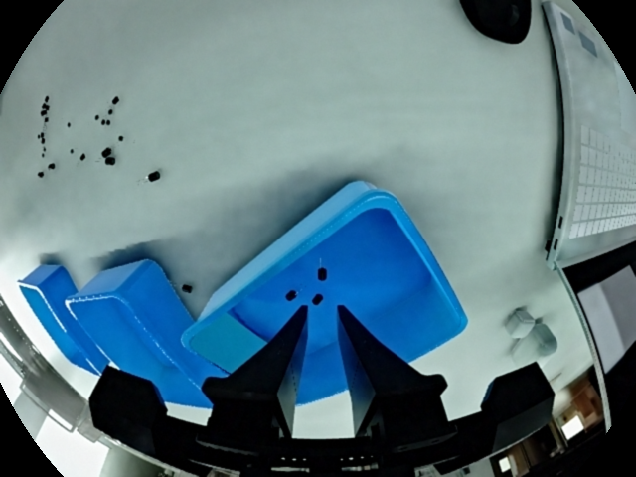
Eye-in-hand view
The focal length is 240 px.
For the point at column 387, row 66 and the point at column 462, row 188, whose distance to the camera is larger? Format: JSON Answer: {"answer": "point at column 462, row 188"}
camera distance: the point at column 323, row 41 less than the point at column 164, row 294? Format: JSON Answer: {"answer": true}
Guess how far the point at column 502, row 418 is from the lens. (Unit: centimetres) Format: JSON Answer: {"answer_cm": 4.6}
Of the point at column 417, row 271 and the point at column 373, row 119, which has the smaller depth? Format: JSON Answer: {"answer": "point at column 373, row 119"}
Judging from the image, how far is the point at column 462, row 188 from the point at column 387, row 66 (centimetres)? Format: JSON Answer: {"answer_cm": 9.8}
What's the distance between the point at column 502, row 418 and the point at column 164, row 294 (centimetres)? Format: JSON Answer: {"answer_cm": 22.9}
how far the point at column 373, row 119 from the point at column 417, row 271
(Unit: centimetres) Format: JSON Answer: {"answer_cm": 11.7}
